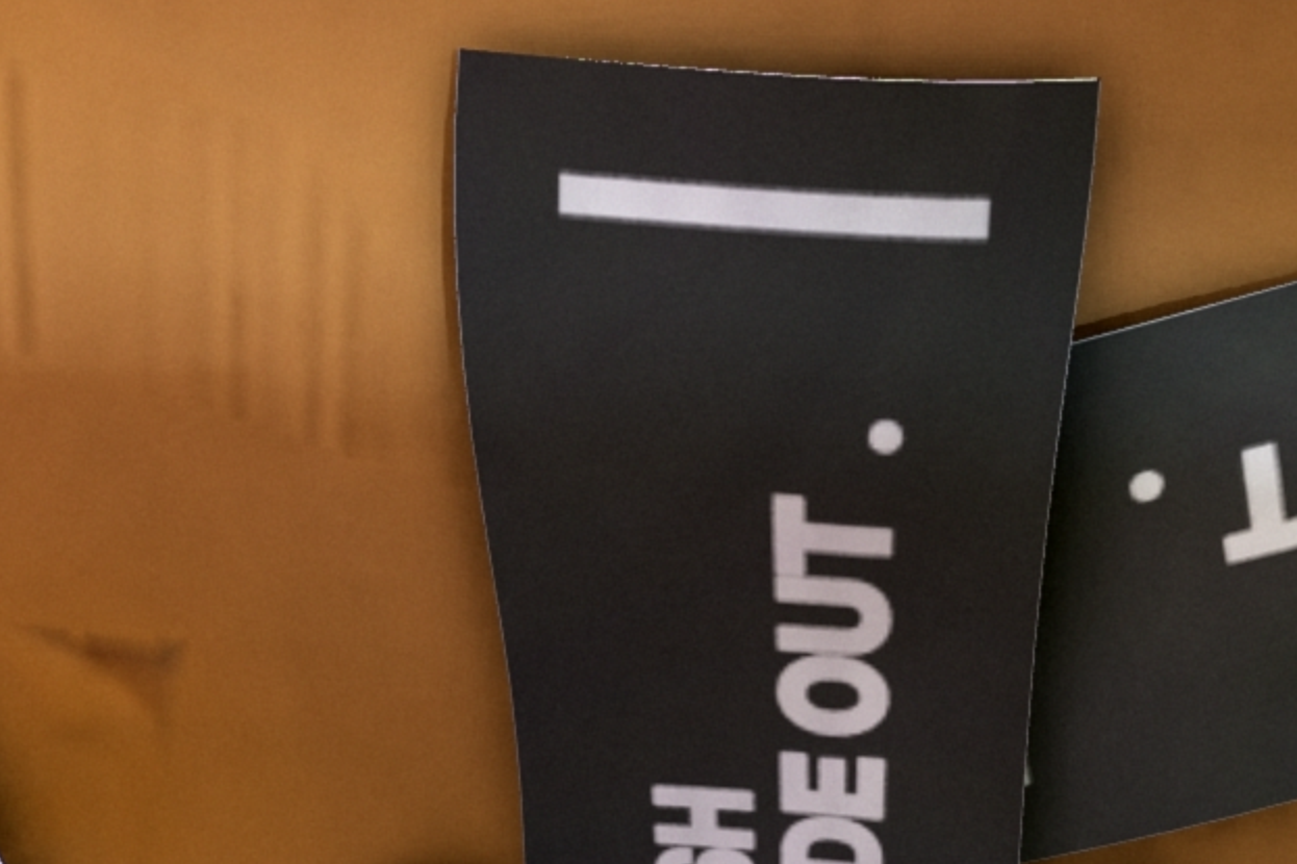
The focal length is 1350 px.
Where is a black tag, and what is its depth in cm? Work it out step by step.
Location: (710, 561)
Edge pixels: (493, 582), (1038, 607)
Size in pixels = sqrt((1038 - 493)^2 + (607 - 582)^2) = 546 px
Real size ≈ 3.9 cm
Distance from the camera = focal length * real size / size in pixels = 1350 * 3.9 / 546 = 9.6 cm
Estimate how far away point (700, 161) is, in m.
0.085
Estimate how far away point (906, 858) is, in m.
0.107
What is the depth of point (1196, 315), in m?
0.092
